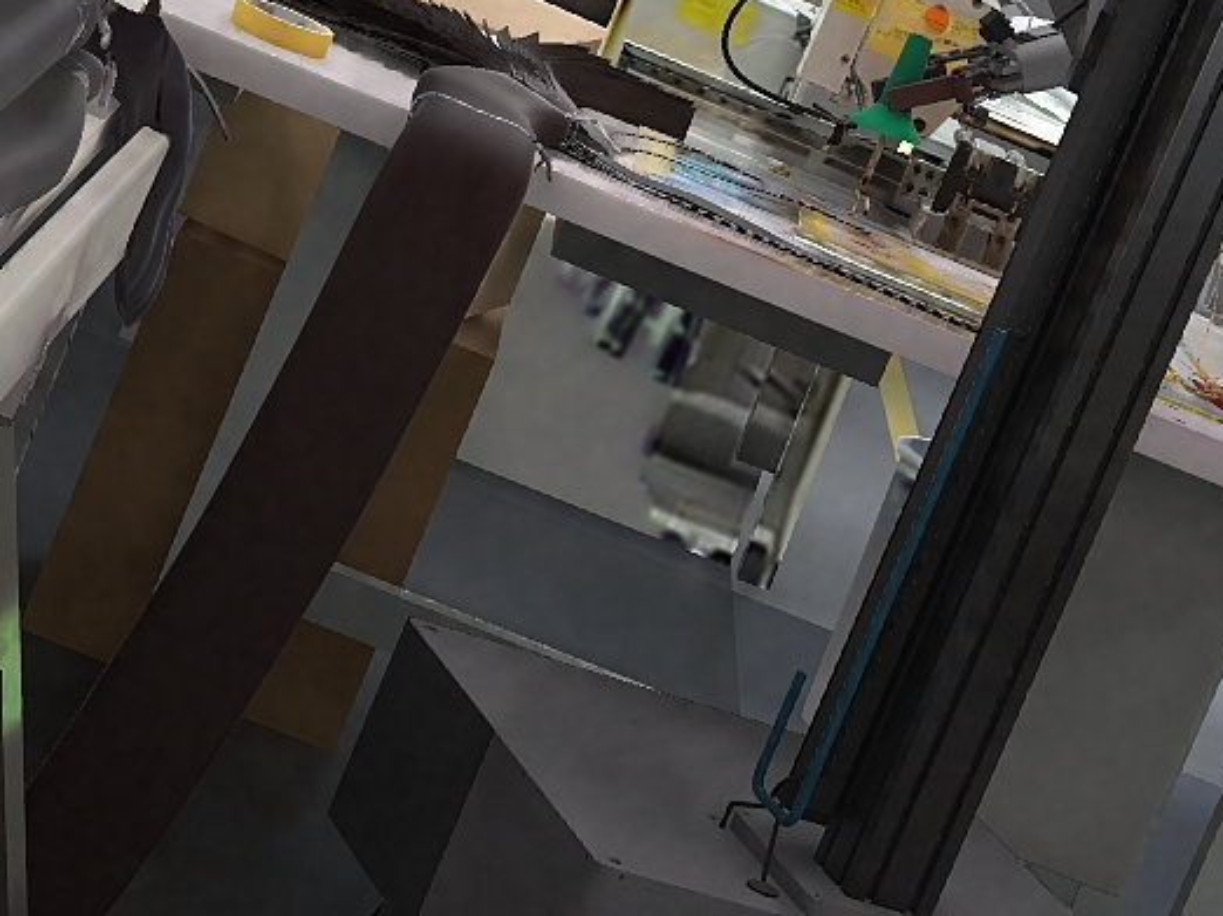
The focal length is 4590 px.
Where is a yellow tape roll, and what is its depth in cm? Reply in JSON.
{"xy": [296, 33], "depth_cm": 409.1}
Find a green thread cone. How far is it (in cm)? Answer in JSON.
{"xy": [914, 62], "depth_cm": 415.9}
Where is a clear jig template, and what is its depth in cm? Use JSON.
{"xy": [837, 237], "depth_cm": 428.0}
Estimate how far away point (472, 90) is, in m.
4.024
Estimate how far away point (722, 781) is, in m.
3.963
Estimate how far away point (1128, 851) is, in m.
4.565
